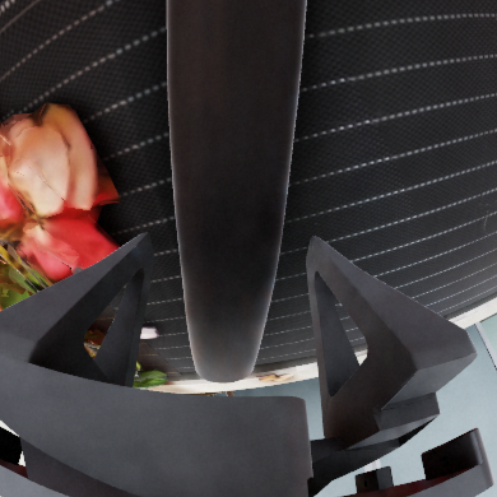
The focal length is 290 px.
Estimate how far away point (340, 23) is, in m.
0.090
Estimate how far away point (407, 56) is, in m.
0.094
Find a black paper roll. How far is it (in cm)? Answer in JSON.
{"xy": [219, 26], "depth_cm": 6.9}
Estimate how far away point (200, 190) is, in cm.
9.9
